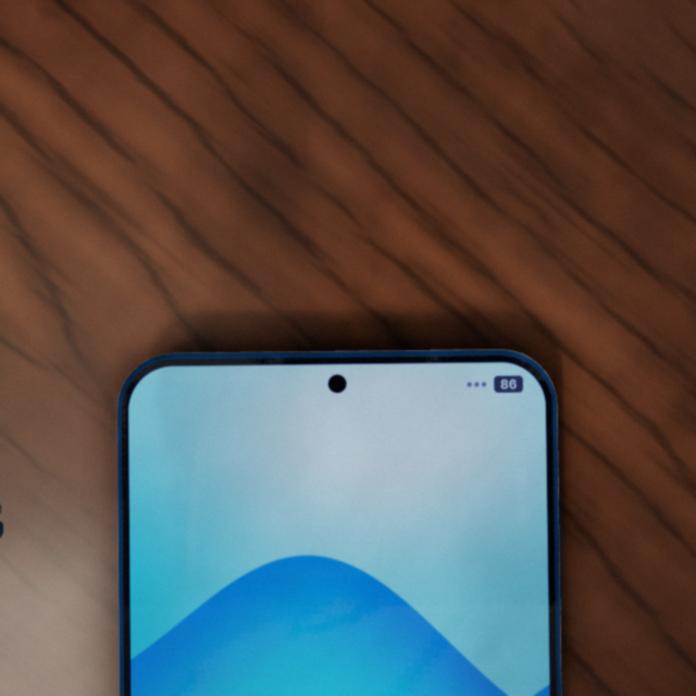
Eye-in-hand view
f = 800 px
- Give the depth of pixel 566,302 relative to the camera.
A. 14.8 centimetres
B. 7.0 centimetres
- A
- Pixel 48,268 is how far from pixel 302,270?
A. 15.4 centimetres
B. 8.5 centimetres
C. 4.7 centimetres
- C
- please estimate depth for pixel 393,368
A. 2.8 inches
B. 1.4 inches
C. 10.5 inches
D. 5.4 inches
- D
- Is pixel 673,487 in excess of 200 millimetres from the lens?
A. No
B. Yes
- A
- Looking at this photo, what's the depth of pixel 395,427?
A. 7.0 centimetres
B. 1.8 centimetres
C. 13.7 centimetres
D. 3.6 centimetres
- C
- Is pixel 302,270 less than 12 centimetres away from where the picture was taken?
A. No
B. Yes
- A
